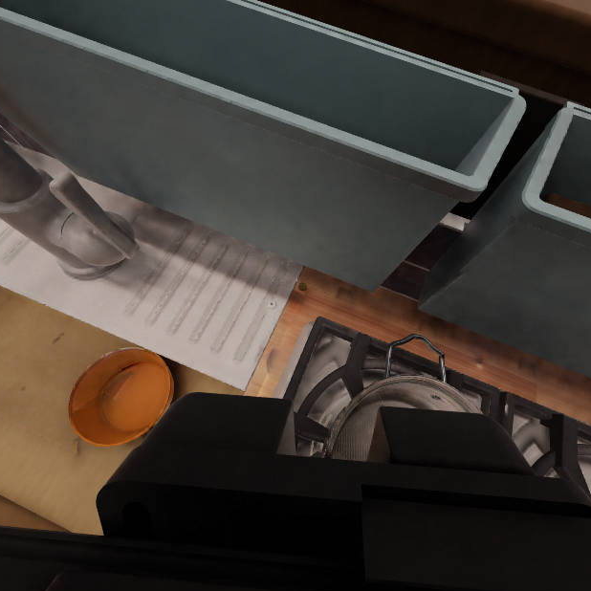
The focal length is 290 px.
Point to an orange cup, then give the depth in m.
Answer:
[100, 414], 0.293 m

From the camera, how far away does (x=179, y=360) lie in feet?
0.721

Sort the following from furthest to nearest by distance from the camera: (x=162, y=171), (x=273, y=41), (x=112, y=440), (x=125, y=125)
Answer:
(x=112, y=440), (x=162, y=171), (x=125, y=125), (x=273, y=41)

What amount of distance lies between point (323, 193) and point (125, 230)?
5.95 inches

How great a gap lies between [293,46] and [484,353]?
0.235 m

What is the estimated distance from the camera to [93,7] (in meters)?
0.121

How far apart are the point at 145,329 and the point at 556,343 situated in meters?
0.261

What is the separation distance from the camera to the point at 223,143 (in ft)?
0.357

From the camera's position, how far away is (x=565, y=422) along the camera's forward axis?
0.173 m

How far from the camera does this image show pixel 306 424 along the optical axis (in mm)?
176

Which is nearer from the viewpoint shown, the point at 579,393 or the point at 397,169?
the point at 397,169

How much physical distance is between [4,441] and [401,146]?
0.390m

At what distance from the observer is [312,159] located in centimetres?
9.5

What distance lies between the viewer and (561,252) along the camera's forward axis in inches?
3.26

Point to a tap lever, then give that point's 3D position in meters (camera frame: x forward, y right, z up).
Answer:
[104,237], at (0.185, -0.112, 0.036)

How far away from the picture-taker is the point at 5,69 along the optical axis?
0.416 ft

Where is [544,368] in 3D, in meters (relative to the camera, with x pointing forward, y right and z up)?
(0.214, 0.198, -0.057)

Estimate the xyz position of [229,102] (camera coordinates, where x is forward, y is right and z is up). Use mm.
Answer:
(85, -19, 58)

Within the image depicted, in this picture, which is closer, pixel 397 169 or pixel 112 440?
pixel 397 169
